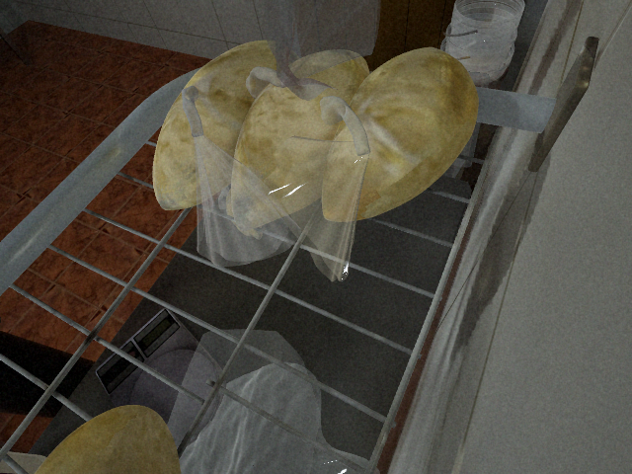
> Tell me the distance between the filled yellow bag at x=233, y=237 and the wire shelf at x=87, y=184. Use a full sentence.
A straight line from the filled yellow bag at x=233, y=237 to the wire shelf at x=87, y=184 would be 15.2 centimeters long.
> Depth difference? the wire shelf at x=87, y=184 vs. the spot at pixel x=389, y=164. Use a full sentence.
Measured from the camera, the wire shelf at x=87, y=184 sits behind the spot at pixel x=389, y=164 by 6.9 centimeters.
> depth from camera for the filled yellow bag at x=233, y=237
Use a full sentence.
The depth of the filled yellow bag at x=233, y=237 is 17.5 centimeters.
> the spot at pixel x=414, y=146 further from lens than the spot at pixel x=27, y=227
Write 1 for yes and 0 for no.
0
> Work out which of the spot at pixel x=268, y=96 and the spot at pixel x=144, y=472 is closer to the camera. Use a full sentence.
Of the spot at pixel x=268, y=96 and the spot at pixel x=144, y=472, nearest the camera position is the spot at pixel x=144, y=472.
